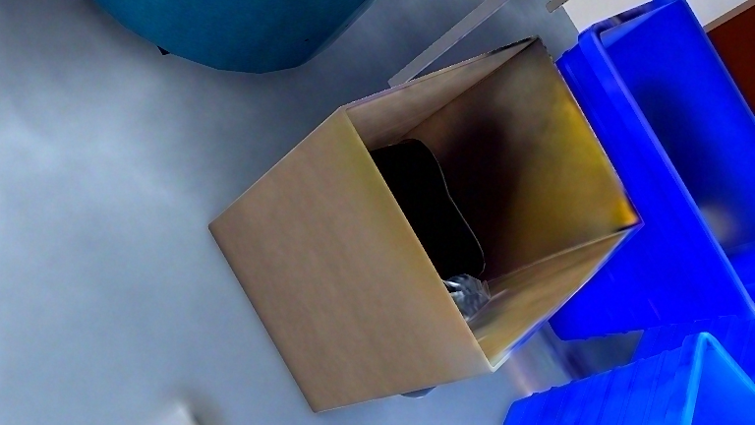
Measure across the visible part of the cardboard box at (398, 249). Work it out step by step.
True size ≈ 55.6 cm
Edge pixels: (264, 325), (597, 138)
Size in pixels = sqrt((597 - 264)^2 + (325 - 138)^2) = 382 px
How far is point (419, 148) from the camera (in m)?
1.130
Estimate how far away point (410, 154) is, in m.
1.100
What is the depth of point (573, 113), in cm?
102.6
